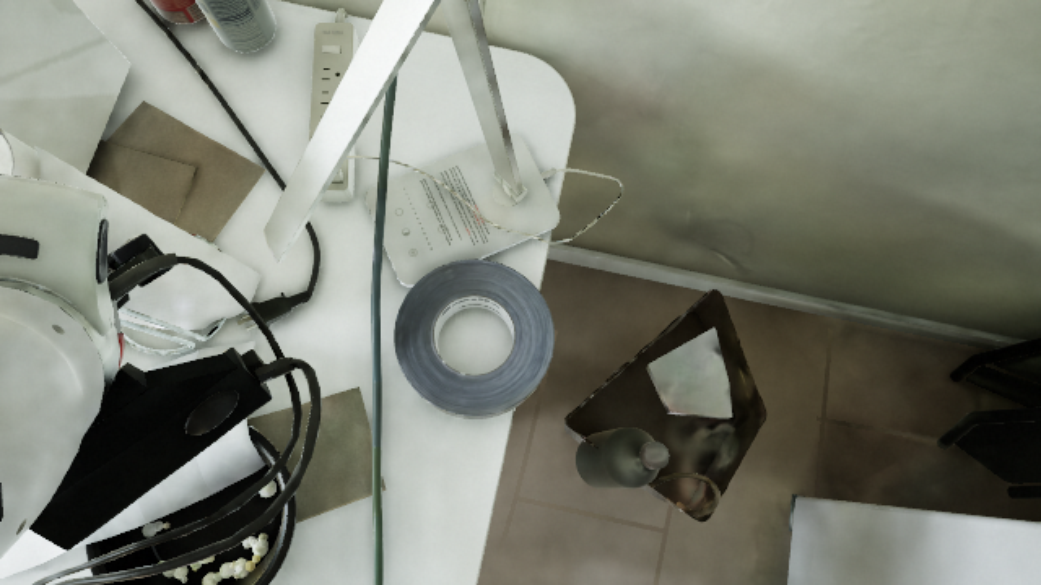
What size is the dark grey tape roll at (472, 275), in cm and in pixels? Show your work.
True size ≈ 15.5 cm
Opposite edges: (393, 339), (554, 339)
Size in the image = 554 − 393 = 161 px
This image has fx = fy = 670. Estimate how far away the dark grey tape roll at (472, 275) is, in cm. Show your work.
Depth = focal length × true size / size in the image = 670 × 15.5 / 161 = 64.5 cm
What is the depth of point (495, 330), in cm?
69.7
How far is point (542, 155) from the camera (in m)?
0.747
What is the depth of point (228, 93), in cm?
75.0
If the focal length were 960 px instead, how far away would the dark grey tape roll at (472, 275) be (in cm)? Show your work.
Depth = focal length × true size / size in the image = 960 × 15.5 / 161 = 92.4 cm
